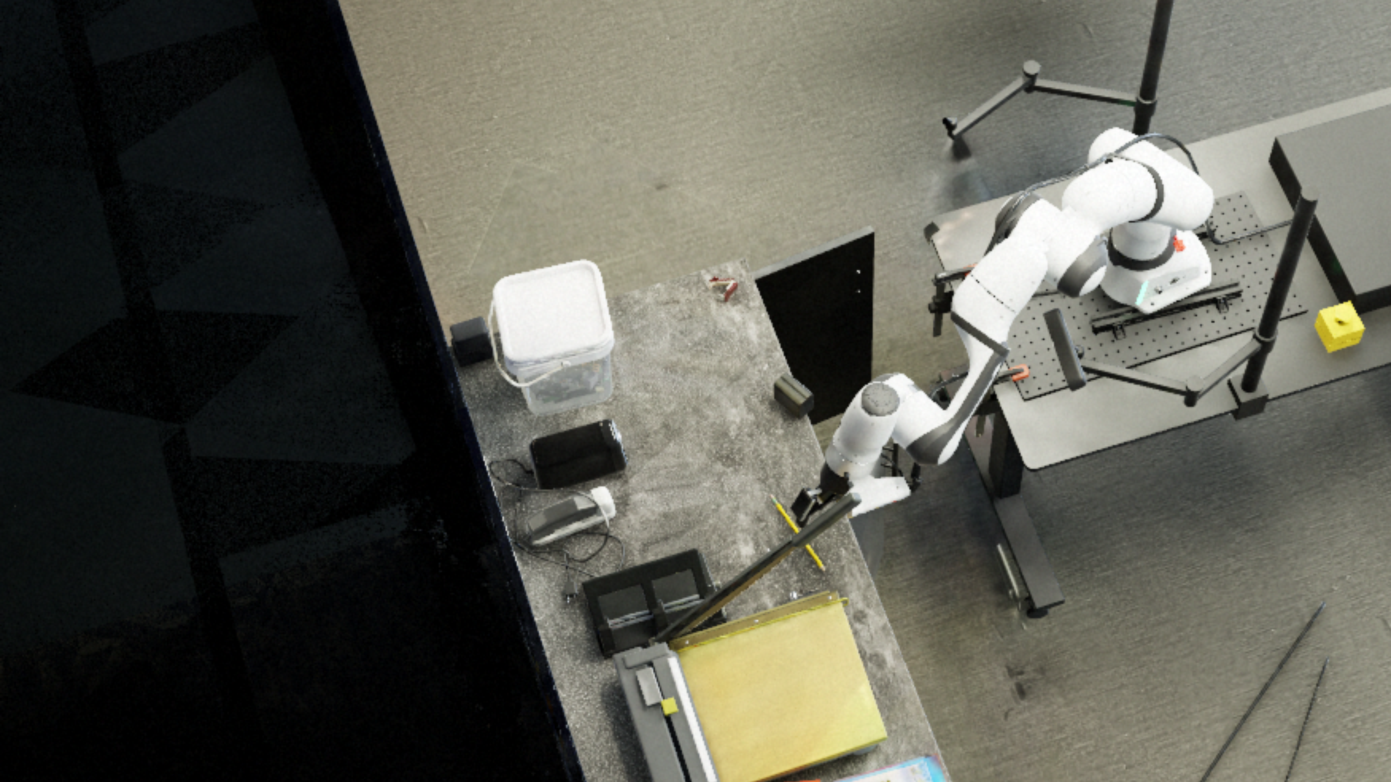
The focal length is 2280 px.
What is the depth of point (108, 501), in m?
4.684
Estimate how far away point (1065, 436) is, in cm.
442.8
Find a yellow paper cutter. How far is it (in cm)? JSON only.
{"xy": [701, 711], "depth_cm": 404.7}
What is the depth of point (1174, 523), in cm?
519.7
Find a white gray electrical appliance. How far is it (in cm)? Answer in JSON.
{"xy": [544, 531], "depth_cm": 421.7}
